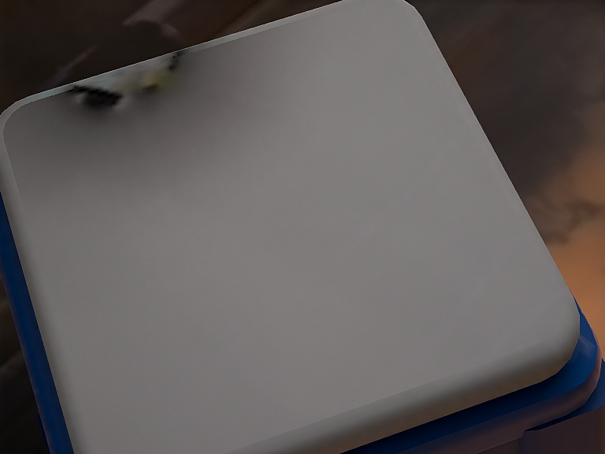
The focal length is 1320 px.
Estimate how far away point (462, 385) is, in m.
0.627
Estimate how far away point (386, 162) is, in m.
0.695
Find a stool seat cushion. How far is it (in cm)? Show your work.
Pixel: (250, 183)
Endpoints: (36, 319), (508, 176)
Size in the image = √((508 - 36)² + (319 - 176)²) = 493 px
Physical size ≈ 25.2 cm
Depth = focal length × physical size / size in the image = 1320 × 25.2 / 493 = 67.5 cm
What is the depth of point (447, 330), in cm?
64.0
